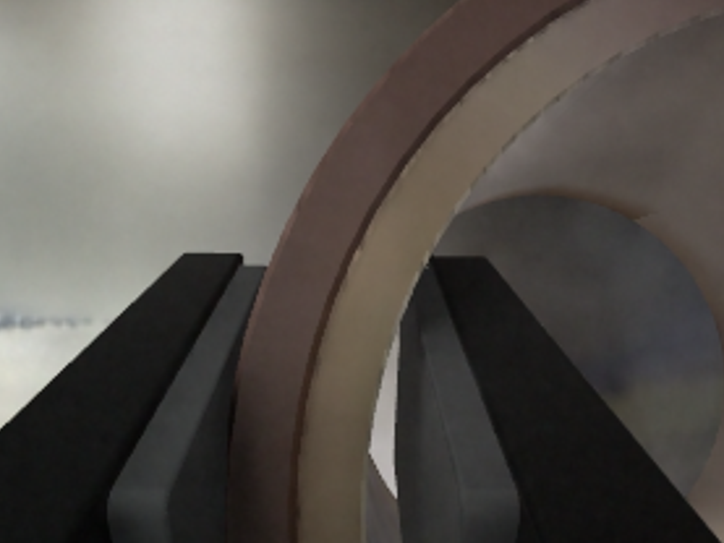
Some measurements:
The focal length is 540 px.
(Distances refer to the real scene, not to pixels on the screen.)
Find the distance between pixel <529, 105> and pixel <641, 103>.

Approximately 31 mm.

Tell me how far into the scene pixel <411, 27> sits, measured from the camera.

Approximately 168 mm.

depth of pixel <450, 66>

Approximately 42 mm.

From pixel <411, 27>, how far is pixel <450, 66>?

Approximately 139 mm.

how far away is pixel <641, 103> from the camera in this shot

Approximately 65 mm.

